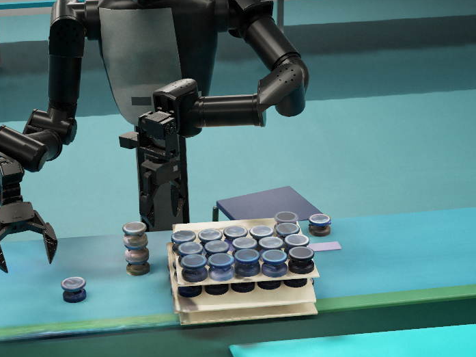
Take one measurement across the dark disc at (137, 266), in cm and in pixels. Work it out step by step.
True size ≈ 6.1 cm
Endpoints: (126, 267), (150, 266)
Apparent size = √((150 - 126)² + (267 - 266)²) = 24 px
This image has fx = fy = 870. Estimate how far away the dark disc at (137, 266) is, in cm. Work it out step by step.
Distance from the camera = focal length × true size / apparent size = 870 × 6.1 / 24 = 221.1 cm
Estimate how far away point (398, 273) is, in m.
2.218
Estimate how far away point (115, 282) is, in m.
2.216
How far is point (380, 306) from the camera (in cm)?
209.9
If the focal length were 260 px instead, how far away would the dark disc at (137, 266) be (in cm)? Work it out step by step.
Distance from the camera = focal length × true size / apparent size = 260 × 6.1 / 24 = 66.1 cm
